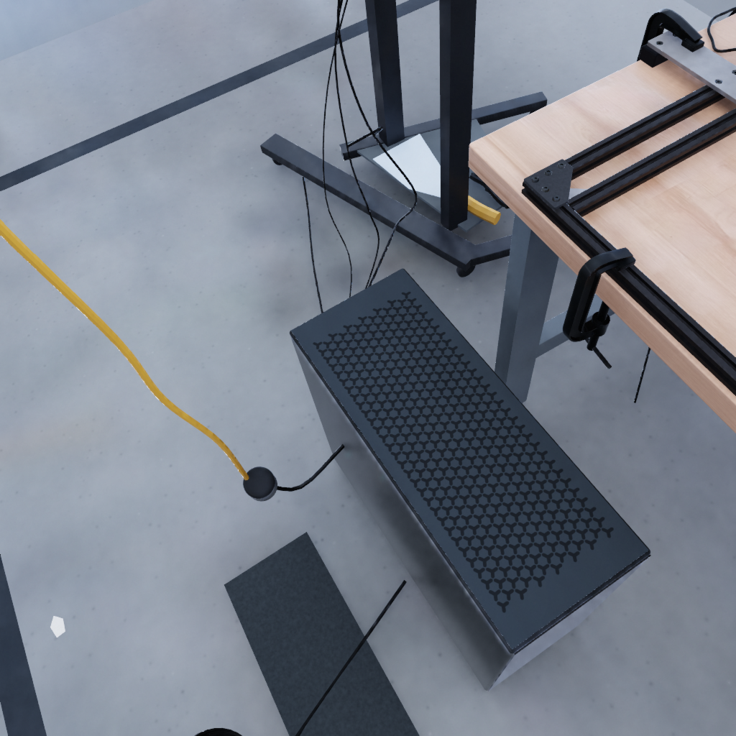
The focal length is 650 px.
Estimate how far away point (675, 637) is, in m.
1.294
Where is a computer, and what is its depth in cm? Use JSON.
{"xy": [459, 494], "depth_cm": 90.4}
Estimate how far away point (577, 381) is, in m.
1.602
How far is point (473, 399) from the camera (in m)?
0.977
